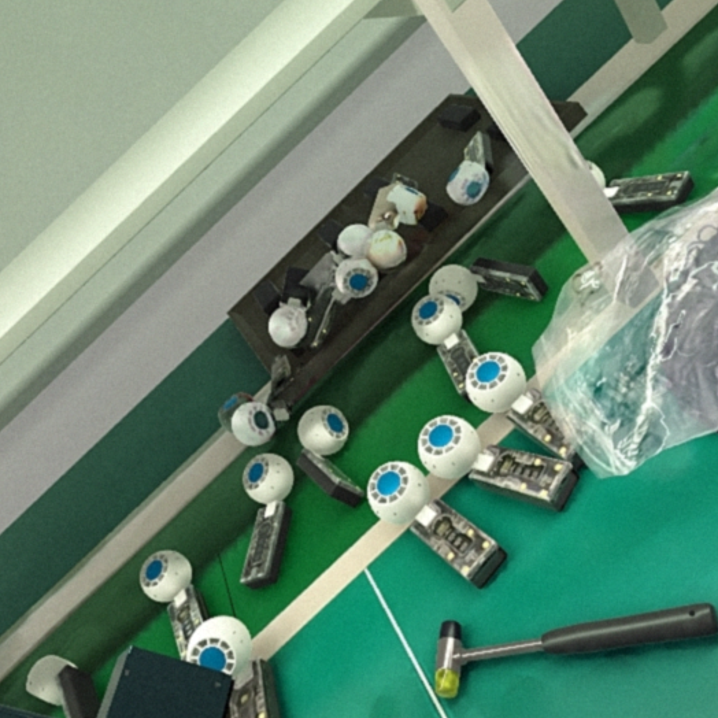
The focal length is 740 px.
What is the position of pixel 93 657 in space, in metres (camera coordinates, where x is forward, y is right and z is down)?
(1.028, -0.368, 0.414)

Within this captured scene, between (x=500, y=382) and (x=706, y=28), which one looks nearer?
(x=500, y=382)

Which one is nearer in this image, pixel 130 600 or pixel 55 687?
pixel 55 687

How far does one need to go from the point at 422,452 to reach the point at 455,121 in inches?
31.58

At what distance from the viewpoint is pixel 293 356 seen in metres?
1.20

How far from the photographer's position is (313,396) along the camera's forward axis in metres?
1.11

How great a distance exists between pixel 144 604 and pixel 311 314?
480 millimetres

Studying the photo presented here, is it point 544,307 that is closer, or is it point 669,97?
point 544,307

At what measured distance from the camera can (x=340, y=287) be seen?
1.13 meters

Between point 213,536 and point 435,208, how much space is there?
600mm

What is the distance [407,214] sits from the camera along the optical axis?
116.0 cm

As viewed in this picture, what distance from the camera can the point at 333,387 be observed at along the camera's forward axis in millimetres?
1090

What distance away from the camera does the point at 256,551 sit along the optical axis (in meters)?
0.90

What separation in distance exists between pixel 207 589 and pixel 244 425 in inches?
9.21

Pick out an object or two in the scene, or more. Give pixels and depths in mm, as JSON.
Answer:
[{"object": "electronic gadget", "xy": [517, 469], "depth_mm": 710}]

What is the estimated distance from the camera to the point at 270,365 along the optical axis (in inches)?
46.76

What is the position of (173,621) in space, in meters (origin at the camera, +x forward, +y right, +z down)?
(0.921, -0.231, 0.327)

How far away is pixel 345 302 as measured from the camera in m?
1.16
